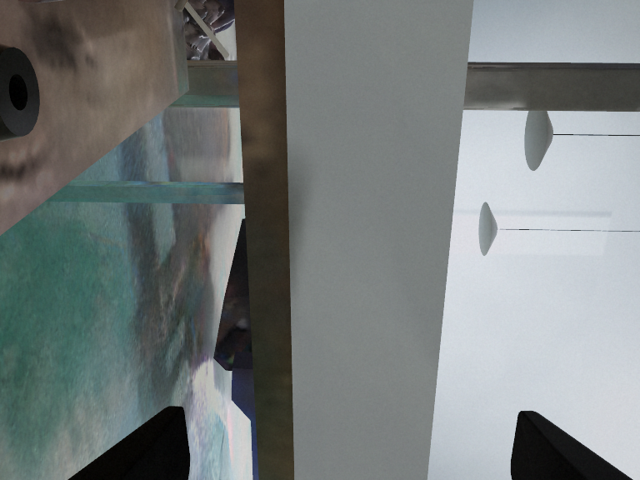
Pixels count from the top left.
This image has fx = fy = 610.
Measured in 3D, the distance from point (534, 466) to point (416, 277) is 4.9 centimeters.
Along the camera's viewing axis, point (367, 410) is 7.9 centimeters out.
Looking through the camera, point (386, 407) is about 7.8 centimeters away.
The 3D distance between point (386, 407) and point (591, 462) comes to 3.2 centimeters.
